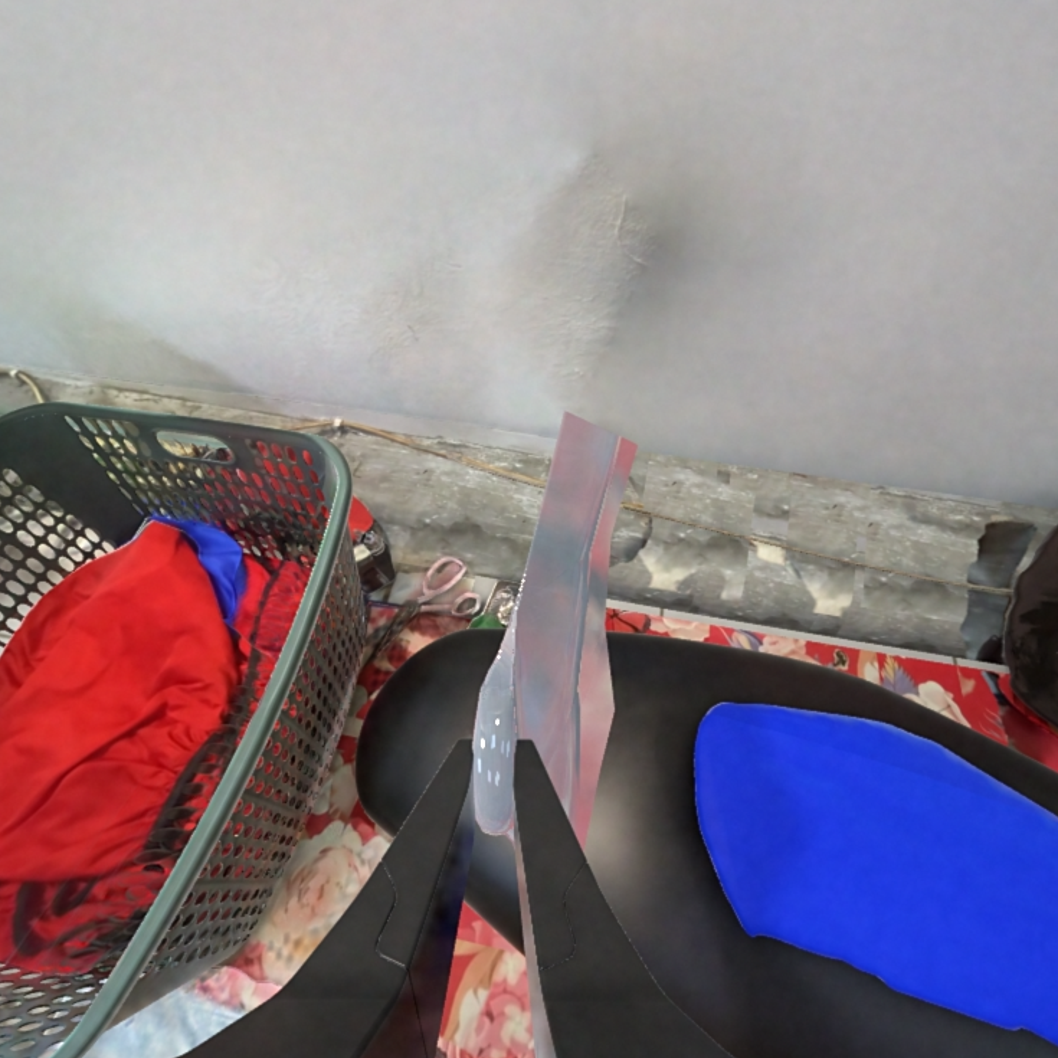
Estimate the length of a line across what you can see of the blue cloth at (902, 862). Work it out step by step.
Physical size: about 17.9 cm
Edges: (862, 970), (945, 748)
Apparent size = sqrt((945 - 862)^2 + (970 - 748)^2) = 237 px
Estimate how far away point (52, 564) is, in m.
0.71
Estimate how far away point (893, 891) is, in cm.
38.7
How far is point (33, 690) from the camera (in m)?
0.64
